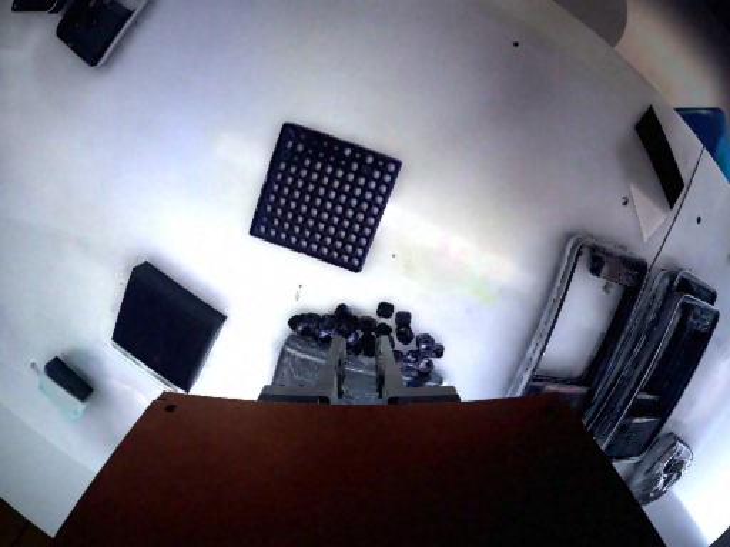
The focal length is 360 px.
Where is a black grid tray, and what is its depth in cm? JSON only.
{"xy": [294, 207], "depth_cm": 22.5}
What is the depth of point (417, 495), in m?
0.079
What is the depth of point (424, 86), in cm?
20.4
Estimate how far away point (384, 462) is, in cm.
9.2
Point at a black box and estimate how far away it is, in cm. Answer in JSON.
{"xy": [144, 324], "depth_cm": 23.2}
